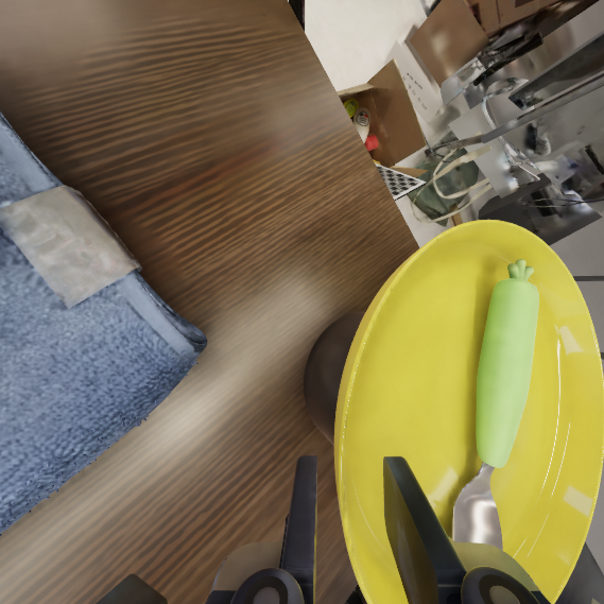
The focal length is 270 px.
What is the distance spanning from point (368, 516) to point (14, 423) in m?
0.142

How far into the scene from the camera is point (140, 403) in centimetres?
13.6

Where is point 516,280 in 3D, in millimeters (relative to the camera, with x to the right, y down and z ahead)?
(109, -12, 129)

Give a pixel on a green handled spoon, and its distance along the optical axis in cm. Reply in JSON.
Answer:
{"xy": [507, 302], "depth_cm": 12.9}

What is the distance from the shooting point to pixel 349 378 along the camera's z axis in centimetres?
9.6

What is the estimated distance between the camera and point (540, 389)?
0.169 m

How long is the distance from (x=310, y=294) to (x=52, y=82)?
0.577 feet

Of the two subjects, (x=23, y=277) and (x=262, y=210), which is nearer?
(x=23, y=277)

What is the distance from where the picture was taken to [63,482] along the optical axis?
13.2 cm

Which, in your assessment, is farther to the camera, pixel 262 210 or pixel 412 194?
pixel 412 194

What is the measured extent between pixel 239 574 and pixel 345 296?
153 millimetres

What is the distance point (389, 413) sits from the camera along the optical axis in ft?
0.411

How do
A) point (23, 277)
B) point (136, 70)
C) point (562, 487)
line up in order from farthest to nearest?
point (562, 487), point (136, 70), point (23, 277)

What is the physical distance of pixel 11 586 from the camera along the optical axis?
146mm

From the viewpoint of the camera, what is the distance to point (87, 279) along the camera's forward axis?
0.404 ft

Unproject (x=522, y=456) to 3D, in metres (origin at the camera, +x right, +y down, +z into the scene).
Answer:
(0.127, 0.084, 0.162)

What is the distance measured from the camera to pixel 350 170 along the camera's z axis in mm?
191

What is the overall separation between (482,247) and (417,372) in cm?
7.9
